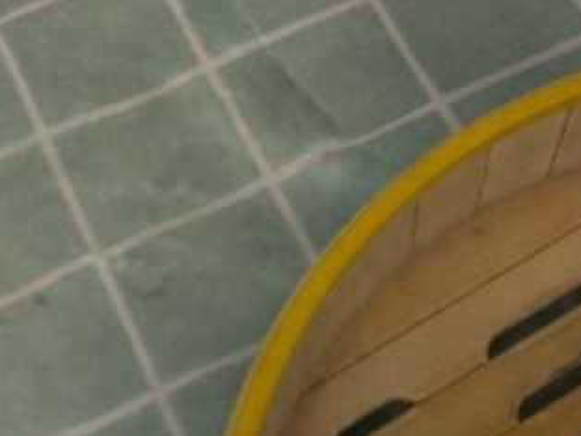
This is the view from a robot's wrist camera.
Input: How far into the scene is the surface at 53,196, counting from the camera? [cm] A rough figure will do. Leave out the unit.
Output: 30
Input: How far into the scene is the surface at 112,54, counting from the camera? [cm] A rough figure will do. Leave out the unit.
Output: 32
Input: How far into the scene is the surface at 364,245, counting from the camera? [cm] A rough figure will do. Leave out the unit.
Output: 22
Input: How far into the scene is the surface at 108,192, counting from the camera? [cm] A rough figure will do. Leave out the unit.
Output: 30
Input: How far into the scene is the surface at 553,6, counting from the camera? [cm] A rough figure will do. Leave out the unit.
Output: 32
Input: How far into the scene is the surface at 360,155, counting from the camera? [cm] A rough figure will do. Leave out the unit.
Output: 30
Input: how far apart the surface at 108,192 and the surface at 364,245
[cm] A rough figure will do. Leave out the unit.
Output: 10
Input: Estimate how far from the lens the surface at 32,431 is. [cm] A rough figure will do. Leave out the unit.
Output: 27
